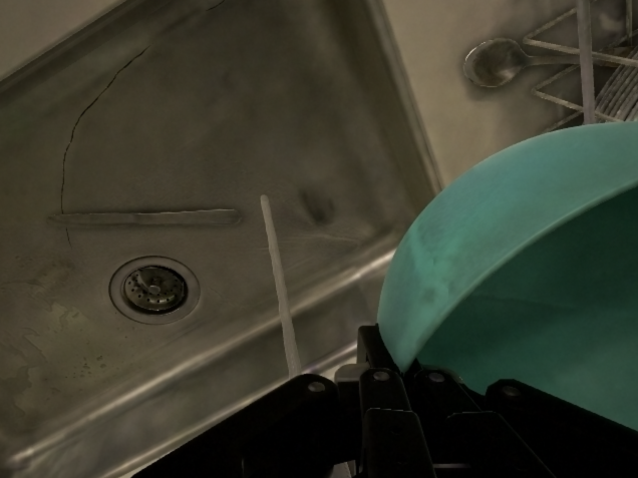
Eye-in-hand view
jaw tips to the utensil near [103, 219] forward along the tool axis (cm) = 35.7
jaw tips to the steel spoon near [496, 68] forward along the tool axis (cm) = 23.4
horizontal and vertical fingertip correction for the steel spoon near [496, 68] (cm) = 13.1 right, then 13.6 up
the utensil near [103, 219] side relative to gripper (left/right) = left
